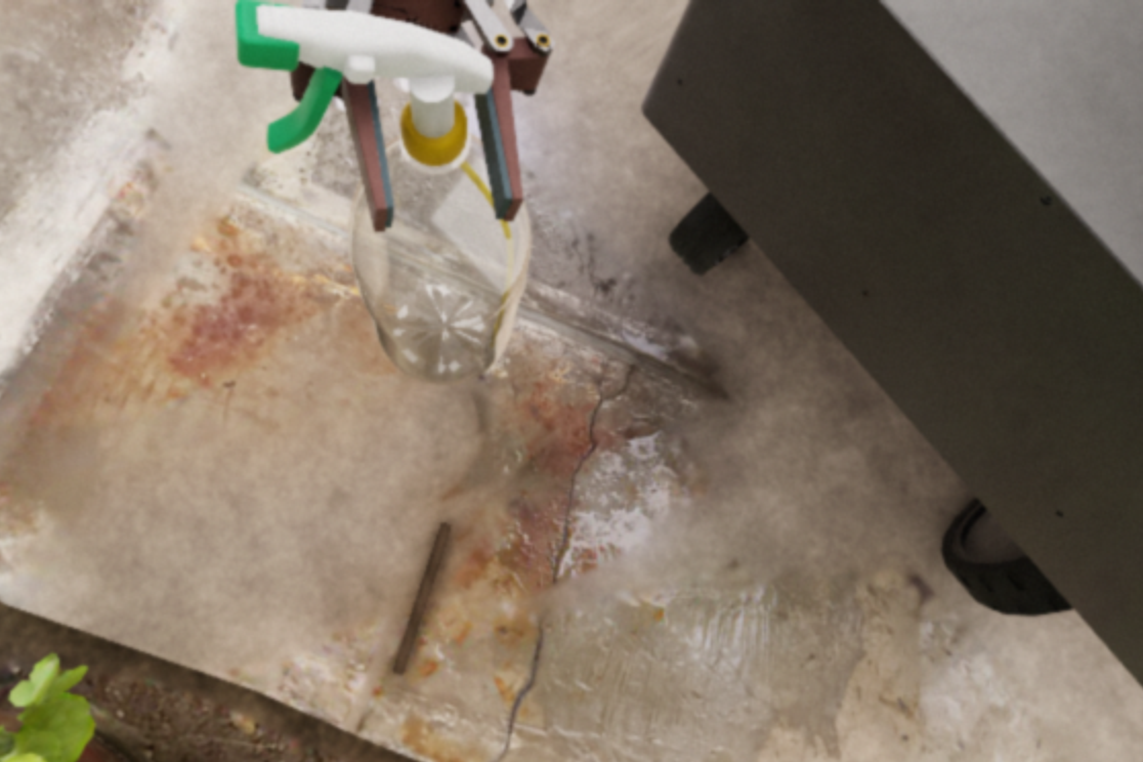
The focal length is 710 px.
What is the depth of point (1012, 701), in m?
0.652
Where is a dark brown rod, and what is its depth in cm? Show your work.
Pixel: (398, 668)
Endpoints: (397, 673), (446, 524)
Span in pixels = √((446 − 397)² + (673 − 524)²) = 157 px
Actual span ≈ 13.3 cm
Distance = focal length × actual span ÷ span in pixels = 710 × 13.3 ÷ 157 = 60.1 cm
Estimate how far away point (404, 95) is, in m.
0.690
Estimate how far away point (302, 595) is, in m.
0.623
